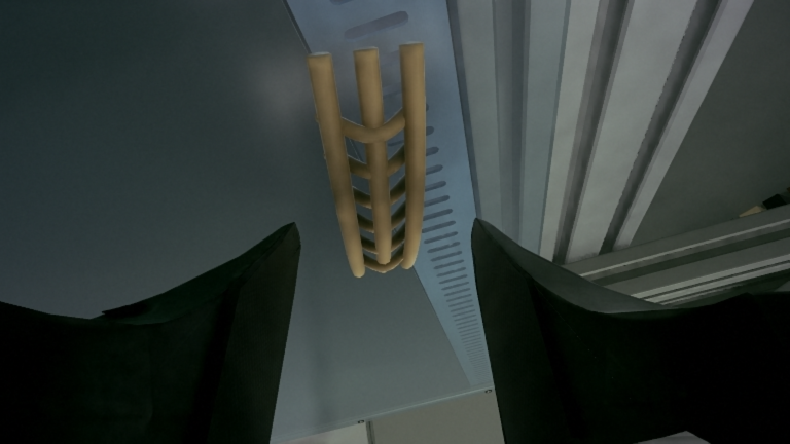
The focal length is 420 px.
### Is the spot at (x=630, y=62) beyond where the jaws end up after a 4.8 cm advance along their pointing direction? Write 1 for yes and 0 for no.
0

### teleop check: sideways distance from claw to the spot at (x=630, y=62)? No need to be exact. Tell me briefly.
Just about 8 cm to the right.

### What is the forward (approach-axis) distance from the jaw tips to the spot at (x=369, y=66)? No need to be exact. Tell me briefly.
Something like 1 cm.

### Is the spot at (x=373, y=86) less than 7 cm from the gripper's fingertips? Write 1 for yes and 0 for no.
1

